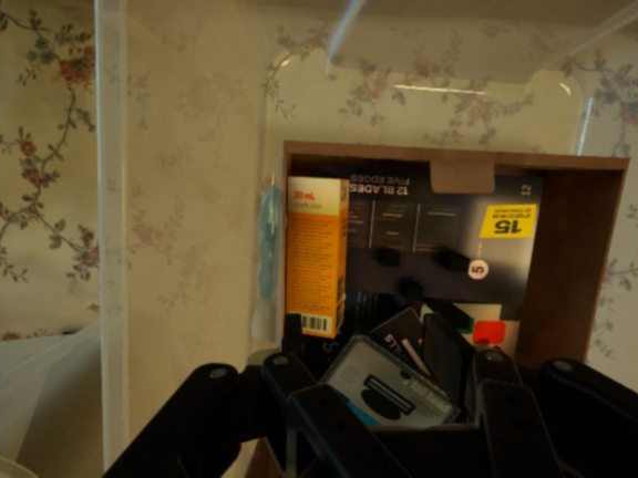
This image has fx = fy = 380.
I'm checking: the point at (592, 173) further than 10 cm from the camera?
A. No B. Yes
B. Yes
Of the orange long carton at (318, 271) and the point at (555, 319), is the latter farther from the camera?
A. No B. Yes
B. Yes
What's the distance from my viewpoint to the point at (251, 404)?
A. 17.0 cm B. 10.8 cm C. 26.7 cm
B. 10.8 cm
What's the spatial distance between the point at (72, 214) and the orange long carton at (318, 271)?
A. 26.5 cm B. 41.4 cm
A. 26.5 cm
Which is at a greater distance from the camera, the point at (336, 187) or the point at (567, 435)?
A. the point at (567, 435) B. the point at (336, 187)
B. the point at (336, 187)
